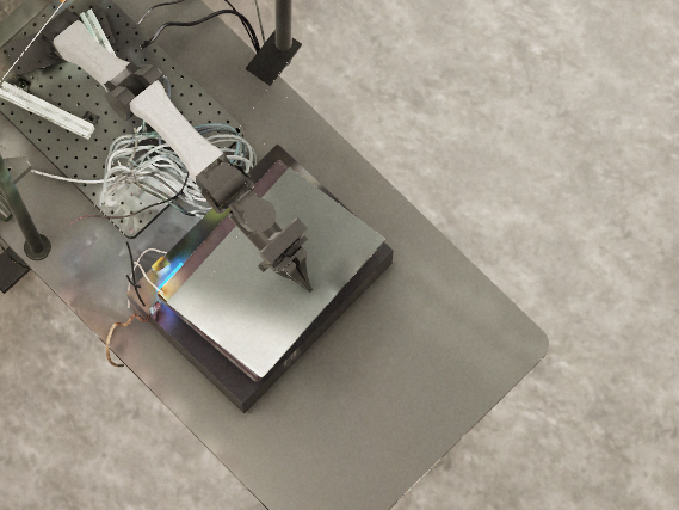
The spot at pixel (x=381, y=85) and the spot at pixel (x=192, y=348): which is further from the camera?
spot at pixel (x=381, y=85)
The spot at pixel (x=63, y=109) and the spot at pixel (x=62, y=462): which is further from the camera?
spot at pixel (x=62, y=462)
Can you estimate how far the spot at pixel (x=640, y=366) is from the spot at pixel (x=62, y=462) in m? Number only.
1.33
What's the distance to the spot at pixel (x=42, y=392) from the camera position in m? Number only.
5.39
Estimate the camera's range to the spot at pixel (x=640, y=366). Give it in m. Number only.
5.44
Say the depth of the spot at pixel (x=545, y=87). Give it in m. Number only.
5.61
